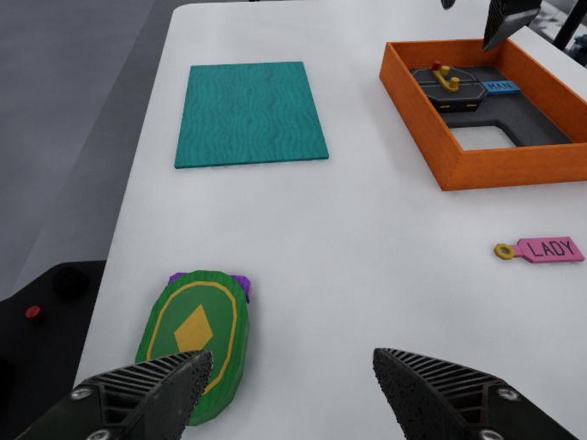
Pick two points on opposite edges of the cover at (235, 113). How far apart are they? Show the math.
Real span ~ 15.4 cm
Edges: (181, 117), (316, 108)
Apparent span = sqrt((316 - 181)**2 + (117 - 108)**2) = 135 px
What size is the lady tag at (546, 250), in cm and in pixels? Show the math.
Real span ~ 6.8 cm
Edges: (494, 252), (578, 249)
Apparent span = sqrt((578 - 494)**2 + (252 - 249)**2) = 84 px
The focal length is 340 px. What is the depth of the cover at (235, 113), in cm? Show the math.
Depth = focal length * real span / apparent span = 340 * 15.4 / 135 = 38.8 cm
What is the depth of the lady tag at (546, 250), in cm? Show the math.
Depth = focal length * real span / apparent span = 340 * 6.8 / 84 = 27.5 cm
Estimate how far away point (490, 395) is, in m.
0.097
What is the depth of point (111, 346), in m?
0.220
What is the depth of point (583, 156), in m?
0.298
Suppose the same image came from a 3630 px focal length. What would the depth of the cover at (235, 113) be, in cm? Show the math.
Depth = focal length * real span / apparent span = 3630 * 15.4 / 135 = 414.1 cm
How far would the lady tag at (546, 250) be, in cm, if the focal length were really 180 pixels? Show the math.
Depth = focal length * real span / apparent span = 180 * 6.8 / 84 = 14.6 cm
